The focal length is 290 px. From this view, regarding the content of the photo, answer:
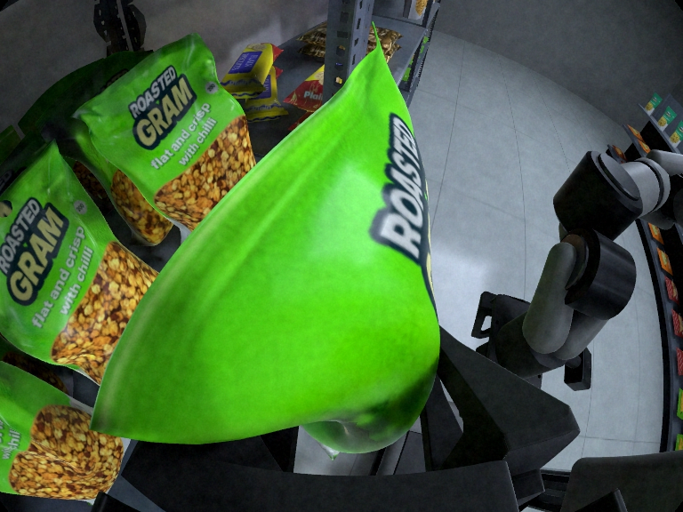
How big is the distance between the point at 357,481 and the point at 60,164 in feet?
0.955

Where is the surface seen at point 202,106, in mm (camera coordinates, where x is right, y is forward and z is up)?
(-145, 250, 156)

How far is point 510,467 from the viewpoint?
0.135 feet

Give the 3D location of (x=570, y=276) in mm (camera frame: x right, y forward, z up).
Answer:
(150, 148, -14)

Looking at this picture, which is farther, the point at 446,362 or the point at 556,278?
the point at 556,278

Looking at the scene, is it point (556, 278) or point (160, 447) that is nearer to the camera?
point (160, 447)

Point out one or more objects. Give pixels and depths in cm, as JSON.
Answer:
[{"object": "green snack bag", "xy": [229, 361], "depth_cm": 4.0}, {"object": "yellow snack packet", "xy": [247, 73], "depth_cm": 39.1}]

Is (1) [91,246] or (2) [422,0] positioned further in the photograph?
(2) [422,0]

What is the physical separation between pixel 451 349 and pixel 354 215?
0.046m

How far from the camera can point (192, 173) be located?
0.817ft

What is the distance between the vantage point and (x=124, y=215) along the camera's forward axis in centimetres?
25.5

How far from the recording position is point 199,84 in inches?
9.67

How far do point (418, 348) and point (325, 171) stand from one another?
0.157 ft

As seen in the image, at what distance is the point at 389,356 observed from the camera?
2.50 inches

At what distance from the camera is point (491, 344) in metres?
0.224

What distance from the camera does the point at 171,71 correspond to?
0.216m

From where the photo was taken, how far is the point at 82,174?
266mm

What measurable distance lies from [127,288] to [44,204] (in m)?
0.111
